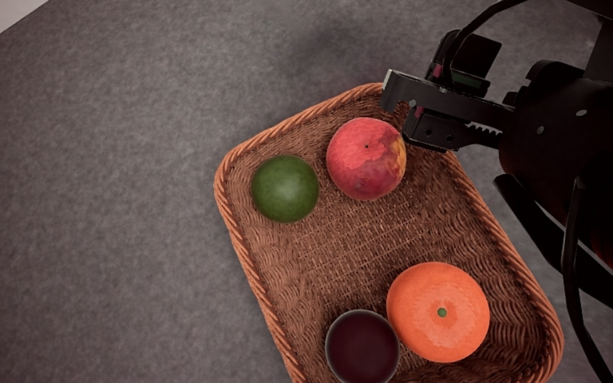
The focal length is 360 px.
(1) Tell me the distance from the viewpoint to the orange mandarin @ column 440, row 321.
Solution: roughly 268 mm
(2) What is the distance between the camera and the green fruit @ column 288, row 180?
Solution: roughly 312 mm
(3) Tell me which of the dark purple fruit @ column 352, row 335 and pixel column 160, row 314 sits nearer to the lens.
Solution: the dark purple fruit @ column 352, row 335
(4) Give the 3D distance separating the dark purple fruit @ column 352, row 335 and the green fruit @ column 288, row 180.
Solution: roughly 135 mm
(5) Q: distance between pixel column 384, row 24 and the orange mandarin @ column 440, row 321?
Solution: roughly 330 mm
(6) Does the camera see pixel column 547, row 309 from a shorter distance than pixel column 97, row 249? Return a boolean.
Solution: true
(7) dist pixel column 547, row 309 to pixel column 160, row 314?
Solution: roughly 344 mm
